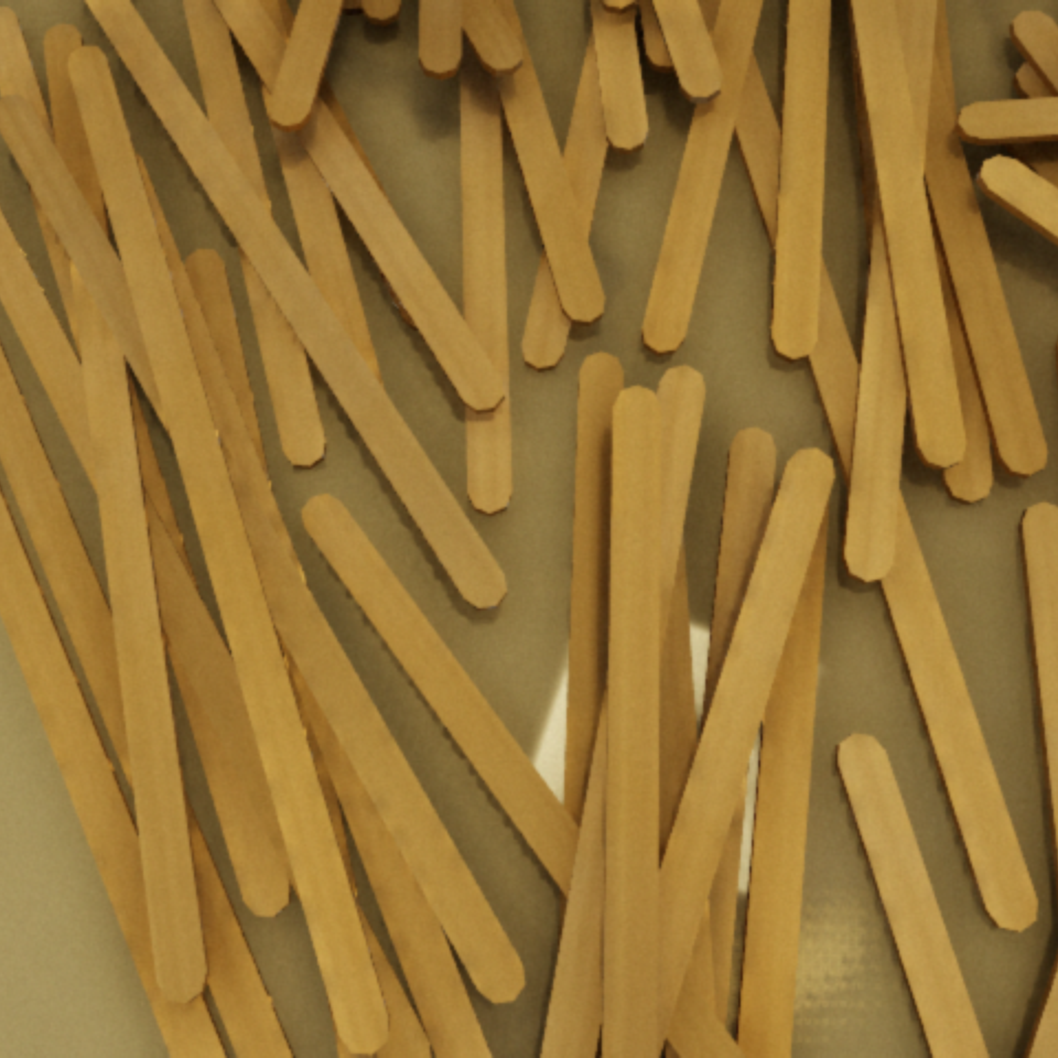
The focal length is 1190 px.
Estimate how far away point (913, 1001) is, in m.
0.128
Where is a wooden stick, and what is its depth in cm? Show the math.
Pixel: (931, 644)
Opposite edges: (893, 555), (1018, 931)
Size in the image = sqrt((1018 - 893)^2 + (931 - 555)^2) = 396 px
Real size ≈ 4.3 cm
Distance from the camera = focal length * real size / size in the image = 1190 * 4.3 / 396 = 12.9 cm
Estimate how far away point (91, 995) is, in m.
0.136
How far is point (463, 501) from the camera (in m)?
0.151
